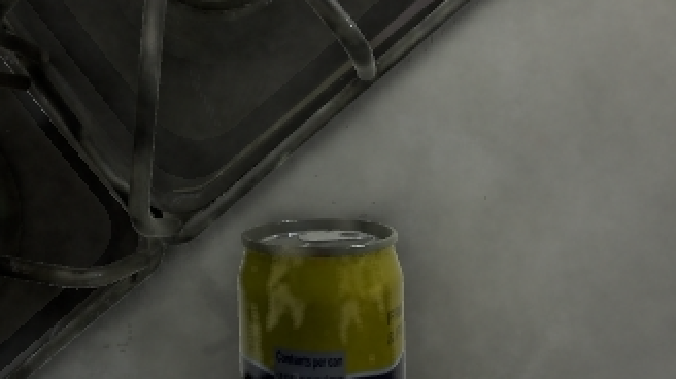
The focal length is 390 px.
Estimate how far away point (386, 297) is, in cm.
11.3
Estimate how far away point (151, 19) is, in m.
0.133
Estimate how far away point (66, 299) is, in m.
0.197
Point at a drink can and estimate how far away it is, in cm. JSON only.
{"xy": [349, 371], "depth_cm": 10.7}
